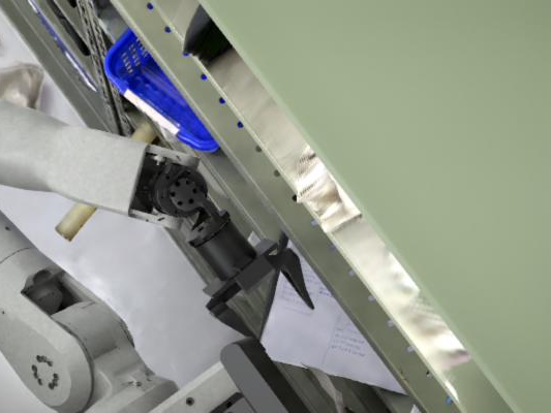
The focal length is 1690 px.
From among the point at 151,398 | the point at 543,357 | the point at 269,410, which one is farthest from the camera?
the point at 151,398

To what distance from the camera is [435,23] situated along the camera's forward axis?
5.435 ft

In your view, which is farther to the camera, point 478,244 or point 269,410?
point 269,410

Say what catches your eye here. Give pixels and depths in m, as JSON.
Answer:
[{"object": "beige cylinder", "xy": [75, 212], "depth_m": 2.864}]

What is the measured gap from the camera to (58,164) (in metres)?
2.07

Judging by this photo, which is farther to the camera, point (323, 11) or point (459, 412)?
point (459, 412)

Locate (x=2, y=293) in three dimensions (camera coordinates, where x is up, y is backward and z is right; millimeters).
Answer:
(-106, -2061, -333)

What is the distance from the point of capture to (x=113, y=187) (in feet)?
6.70

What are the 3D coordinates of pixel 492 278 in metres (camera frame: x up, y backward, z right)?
(-0.068, -1.595, 0.205)

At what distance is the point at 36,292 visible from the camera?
208.1cm

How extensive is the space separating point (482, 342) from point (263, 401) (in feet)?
1.16

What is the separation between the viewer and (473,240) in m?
1.60

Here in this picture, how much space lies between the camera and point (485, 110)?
5.365ft

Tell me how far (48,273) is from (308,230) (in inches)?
12.96

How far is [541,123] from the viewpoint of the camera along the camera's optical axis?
163.3 cm

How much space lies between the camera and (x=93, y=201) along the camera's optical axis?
204.4 centimetres

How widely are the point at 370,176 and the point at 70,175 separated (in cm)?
55.5

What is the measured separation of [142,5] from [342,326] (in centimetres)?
52.4
